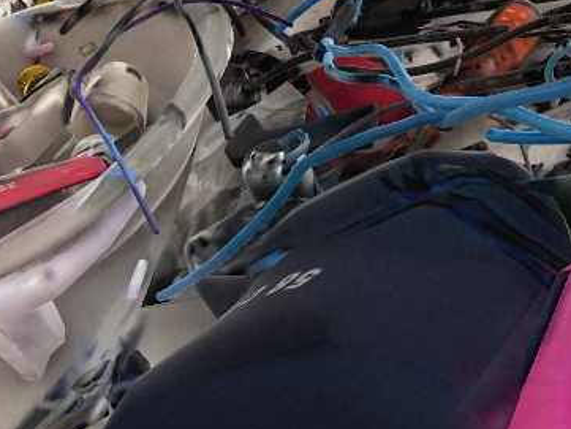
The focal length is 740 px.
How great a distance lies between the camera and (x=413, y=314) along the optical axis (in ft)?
0.543

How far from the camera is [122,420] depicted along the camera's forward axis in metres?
0.170

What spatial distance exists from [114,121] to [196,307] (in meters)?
0.164

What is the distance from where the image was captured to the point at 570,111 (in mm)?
341

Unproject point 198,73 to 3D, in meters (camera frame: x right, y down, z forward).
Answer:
(-0.043, -0.070, 0.364)

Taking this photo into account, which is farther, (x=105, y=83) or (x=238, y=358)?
(x=105, y=83)

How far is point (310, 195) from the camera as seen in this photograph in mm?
337

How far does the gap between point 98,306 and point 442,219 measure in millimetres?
209

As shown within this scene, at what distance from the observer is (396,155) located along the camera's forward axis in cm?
35.0

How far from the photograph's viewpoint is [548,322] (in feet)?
0.551

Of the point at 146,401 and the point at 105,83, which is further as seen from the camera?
the point at 105,83

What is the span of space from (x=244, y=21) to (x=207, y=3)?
51 mm

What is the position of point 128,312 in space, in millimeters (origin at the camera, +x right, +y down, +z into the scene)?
(-76, 48, 353)

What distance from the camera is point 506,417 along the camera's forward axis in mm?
143

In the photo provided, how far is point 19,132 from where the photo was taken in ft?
1.402

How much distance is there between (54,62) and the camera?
1.722 feet

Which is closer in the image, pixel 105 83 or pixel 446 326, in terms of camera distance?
pixel 446 326

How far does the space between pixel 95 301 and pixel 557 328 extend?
0.254 m

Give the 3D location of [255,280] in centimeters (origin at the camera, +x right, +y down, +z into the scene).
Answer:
(-1.0, 2.2, 24.9)

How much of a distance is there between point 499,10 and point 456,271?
0.723ft

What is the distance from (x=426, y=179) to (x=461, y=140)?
0.412 feet
